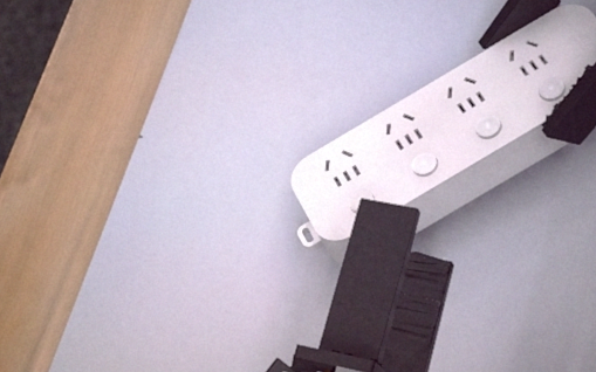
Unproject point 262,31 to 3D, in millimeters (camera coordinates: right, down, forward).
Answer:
(-23, -103, 993)

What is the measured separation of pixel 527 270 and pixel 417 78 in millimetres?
146

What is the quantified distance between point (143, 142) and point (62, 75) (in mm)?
97

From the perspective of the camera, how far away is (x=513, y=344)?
0.878 m

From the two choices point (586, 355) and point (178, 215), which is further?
point (178, 215)

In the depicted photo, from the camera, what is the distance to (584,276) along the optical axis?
34.66 inches

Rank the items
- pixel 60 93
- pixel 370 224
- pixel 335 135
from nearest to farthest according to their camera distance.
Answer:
pixel 370 224 < pixel 335 135 < pixel 60 93

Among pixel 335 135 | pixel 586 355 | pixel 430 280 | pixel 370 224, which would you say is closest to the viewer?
pixel 370 224

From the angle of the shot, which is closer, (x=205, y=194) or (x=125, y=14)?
(x=205, y=194)

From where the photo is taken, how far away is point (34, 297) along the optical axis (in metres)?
0.992

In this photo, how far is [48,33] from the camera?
1817 mm

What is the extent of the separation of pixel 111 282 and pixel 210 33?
180mm

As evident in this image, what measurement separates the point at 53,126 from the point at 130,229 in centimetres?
11.2

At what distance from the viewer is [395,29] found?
0.968 metres

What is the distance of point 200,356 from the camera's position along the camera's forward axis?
927mm

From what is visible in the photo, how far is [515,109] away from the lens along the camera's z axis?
0.860 m

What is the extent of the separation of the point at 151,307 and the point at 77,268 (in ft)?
0.238

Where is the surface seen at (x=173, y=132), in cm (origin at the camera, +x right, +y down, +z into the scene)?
(-8.2, -3.5, 98.5)

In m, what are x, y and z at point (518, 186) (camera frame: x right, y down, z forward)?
(0.133, 0.000, 0.910)

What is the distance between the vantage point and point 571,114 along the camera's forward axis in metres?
0.837

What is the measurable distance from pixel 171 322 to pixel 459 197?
20.3cm

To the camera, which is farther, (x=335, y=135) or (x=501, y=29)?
(x=335, y=135)

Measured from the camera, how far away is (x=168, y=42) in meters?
1.032
